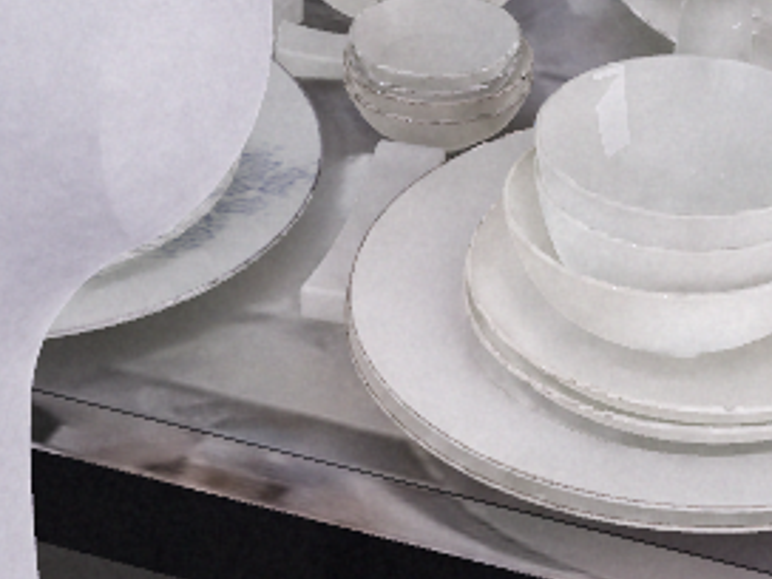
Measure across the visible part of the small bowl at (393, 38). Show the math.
Actual span ≈ 7.2 cm
Edge pixels: (349, 41), (519, 41)
Span in the image = 519 - 349 = 170 px
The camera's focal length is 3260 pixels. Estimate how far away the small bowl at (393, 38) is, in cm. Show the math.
Depth = focal length * actual span / span in the image = 3260 * 7.2 / 170 = 138.1 cm
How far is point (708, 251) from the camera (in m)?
1.159
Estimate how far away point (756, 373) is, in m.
1.219
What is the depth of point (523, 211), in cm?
123.1
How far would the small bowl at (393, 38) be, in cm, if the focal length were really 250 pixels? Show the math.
Depth = focal length * actual span / span in the image = 250 * 7.2 / 170 = 10.6 cm
